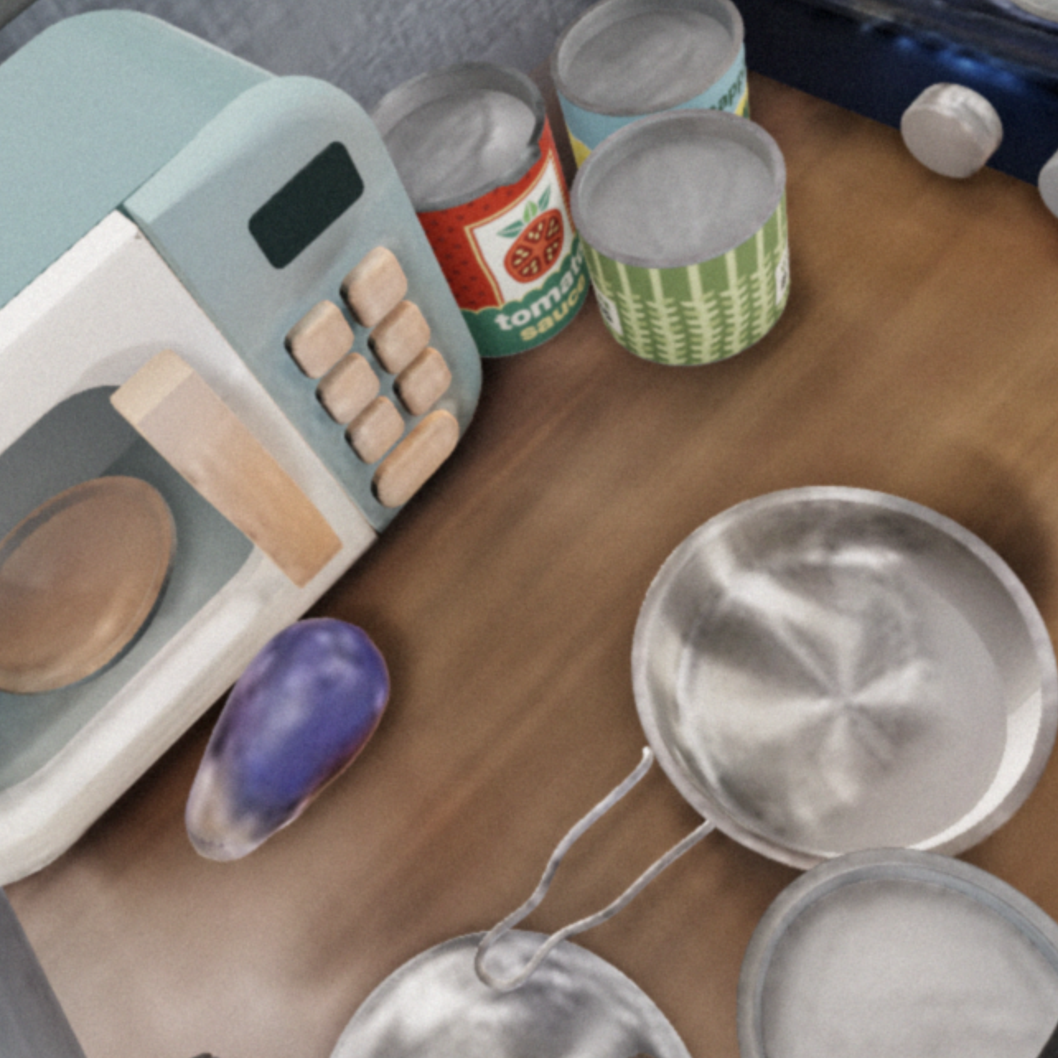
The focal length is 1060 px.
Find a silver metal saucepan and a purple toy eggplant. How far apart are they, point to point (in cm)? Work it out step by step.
Silver metal saucepan: at (908, 712), depth ≈ 26.9 cm
Purple toy eggplant: at (341, 697), depth ≈ 28.2 cm
Difference across the image ≈ 14.6 cm
Depth difference = 28.2 − 26.9 = 1.3 cm
Straight-line distance = √(difference across the image² + depth difference²) = √(14.6² + 1.3²) = 14.7 cm
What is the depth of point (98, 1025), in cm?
29.1
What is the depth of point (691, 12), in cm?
36.8
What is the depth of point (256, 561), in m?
0.32
